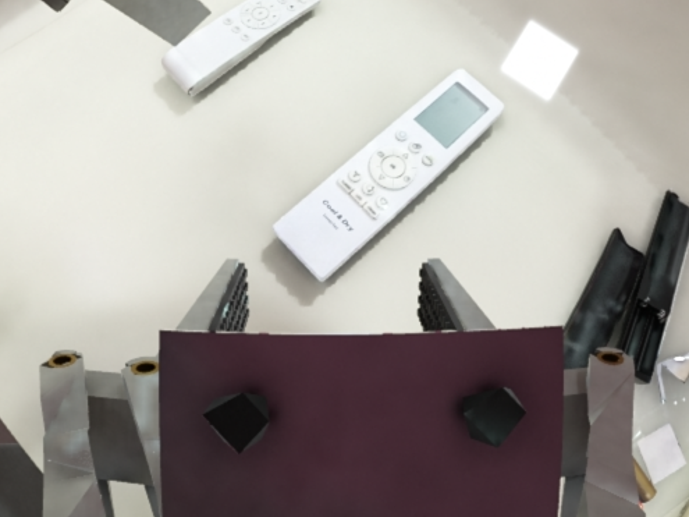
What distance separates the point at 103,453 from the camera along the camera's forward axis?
0.104 m

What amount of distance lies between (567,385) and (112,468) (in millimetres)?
95

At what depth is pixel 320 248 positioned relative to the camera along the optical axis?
1.174 ft

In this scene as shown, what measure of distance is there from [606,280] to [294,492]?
39.2cm

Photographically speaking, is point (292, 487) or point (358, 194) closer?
point (292, 487)

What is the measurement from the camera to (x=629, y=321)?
0.352 meters

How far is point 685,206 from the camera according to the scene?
15.18 inches

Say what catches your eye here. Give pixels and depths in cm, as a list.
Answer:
- small white remote [196, 59]: 39.1 cm
- large white remote [320, 219]: 36.3 cm

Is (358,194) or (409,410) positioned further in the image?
(358,194)

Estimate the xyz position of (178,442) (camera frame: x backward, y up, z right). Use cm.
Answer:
(-3.4, -1.2, -1.1)

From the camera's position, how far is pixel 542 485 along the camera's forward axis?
0.114 ft

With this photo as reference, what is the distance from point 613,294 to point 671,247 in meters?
0.064

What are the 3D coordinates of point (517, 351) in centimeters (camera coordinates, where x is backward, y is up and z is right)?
(-3.6, -0.6, 1.1)

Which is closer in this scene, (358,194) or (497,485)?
(497,485)

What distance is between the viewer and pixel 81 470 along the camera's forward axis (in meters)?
0.074

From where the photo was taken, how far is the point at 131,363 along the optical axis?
10.4cm

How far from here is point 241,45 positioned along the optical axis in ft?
1.307
